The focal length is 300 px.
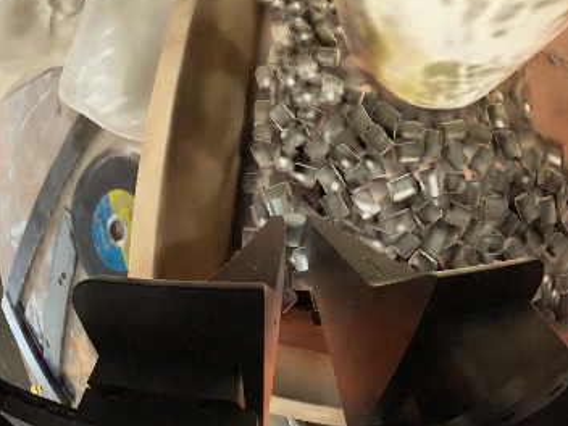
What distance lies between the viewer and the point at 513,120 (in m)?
0.116

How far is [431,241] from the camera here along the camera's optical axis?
0.122 metres

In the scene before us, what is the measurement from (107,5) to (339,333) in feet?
0.521

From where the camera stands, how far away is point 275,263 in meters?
0.068

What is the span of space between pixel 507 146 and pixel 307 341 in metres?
0.138

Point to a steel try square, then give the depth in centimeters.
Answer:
[47,199], 21.3 centimeters

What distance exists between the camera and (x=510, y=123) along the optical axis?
116 mm

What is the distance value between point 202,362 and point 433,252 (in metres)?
0.112

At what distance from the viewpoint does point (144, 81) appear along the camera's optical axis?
0.113 m

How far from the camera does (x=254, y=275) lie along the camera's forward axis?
62 mm

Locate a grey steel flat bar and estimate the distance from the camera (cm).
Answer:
[58, 292], 21.4 cm

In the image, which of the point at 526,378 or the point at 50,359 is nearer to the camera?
the point at 526,378

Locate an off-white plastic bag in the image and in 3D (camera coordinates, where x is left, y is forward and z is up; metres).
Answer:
(13, 41), at (0.192, 0.124, 0.122)

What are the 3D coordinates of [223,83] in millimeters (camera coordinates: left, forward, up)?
(27, 127, 60)

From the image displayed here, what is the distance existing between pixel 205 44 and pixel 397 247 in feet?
0.394

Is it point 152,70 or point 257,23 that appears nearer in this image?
point 152,70

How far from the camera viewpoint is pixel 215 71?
11.8cm

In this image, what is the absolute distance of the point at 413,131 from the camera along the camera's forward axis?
0.122 metres

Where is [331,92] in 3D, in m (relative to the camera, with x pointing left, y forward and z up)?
(-0.023, 0.131, 0.056)

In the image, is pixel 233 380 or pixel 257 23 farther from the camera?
pixel 257 23
